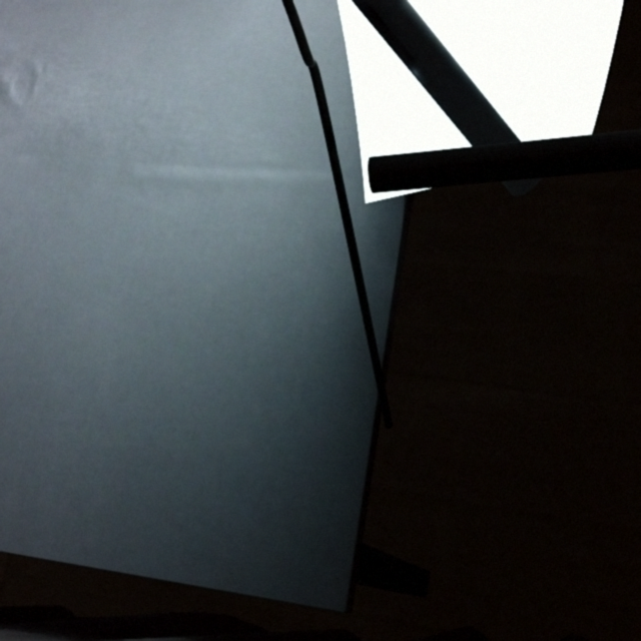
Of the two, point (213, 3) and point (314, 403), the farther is point (213, 3).
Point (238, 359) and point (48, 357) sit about 178 millimeters from each other.
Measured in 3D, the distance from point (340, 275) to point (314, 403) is 110 millimeters.
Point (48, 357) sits 839 millimeters from the camera.
